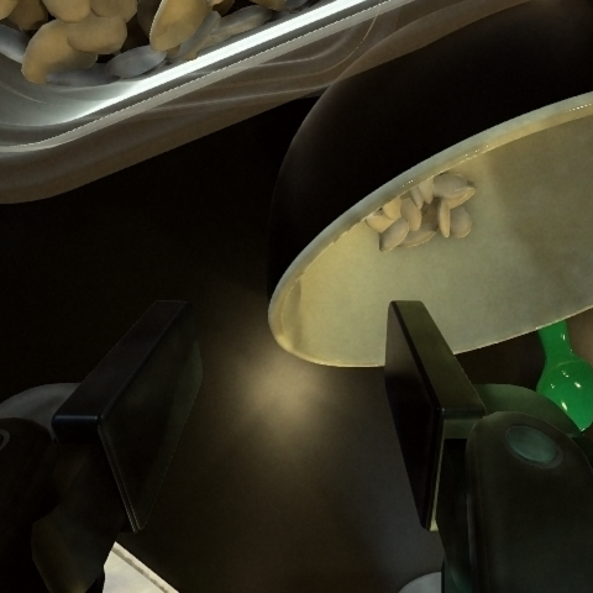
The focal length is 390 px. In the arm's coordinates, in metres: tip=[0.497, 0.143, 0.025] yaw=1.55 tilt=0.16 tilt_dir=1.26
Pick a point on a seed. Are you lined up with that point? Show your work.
Seed: pixel (424, 231)
Spot straight below the gripper: (286, 302)
Offset right in the picture ≈ 0.055 m
Offset up in the picture ≈ 0.003 m
Picture right, in the arm's axes = (cos(yaw), sin(yaw)) = (cos(1.55), sin(1.55)) = (0.021, 1.000)
Picture up, in the arm's axes = (-sin(yaw), cos(yaw)) = (-1.000, 0.021)
Move = offset right · picture right + offset up · picture up = 0.055 · (0.021, 1.000) + 0.003 · (-1.000, 0.021) = (-0.002, 0.055) m
Goal = tip + move = (0.497, 0.143) + (-0.002, 0.055) = (0.495, 0.198) m
Length of the move = √((-0.002)² + 0.055²) = 0.055 m
Lined up (within 0.02 m)? 0.055 ≥ 0.02, so no
